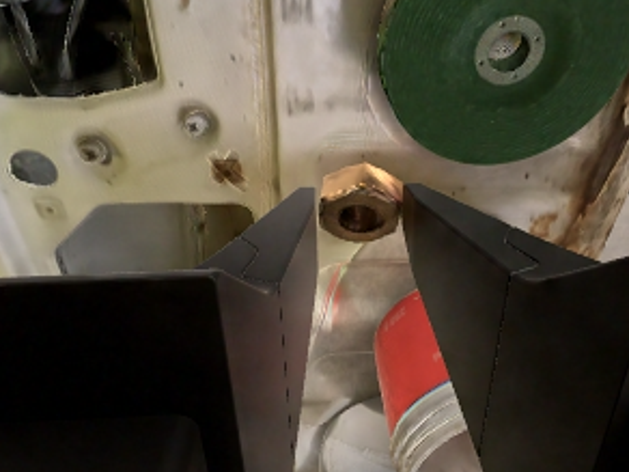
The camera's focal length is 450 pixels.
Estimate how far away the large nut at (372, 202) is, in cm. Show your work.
True size ≈ 1.9 cm
Opposite edges: (319, 202), (402, 202)
Apparent size = 402 − 319 = 83 px
Depth = focal length × true size ÷ apparent size = 450 × 1.9 ÷ 83 = 10.3 cm
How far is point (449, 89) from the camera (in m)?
0.178
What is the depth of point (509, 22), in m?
0.168
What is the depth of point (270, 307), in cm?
5.4
